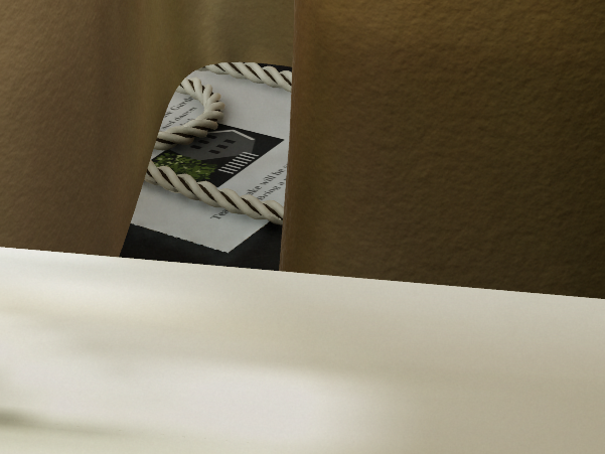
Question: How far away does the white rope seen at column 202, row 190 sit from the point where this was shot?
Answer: 4.2 feet

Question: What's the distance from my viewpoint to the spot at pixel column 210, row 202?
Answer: 4.2 feet

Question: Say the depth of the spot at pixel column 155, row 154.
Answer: 4.4 feet

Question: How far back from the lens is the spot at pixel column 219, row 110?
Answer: 4.5 feet

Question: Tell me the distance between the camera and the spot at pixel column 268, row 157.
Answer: 4.4 feet

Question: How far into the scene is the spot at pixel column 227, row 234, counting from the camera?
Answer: 4.2 feet

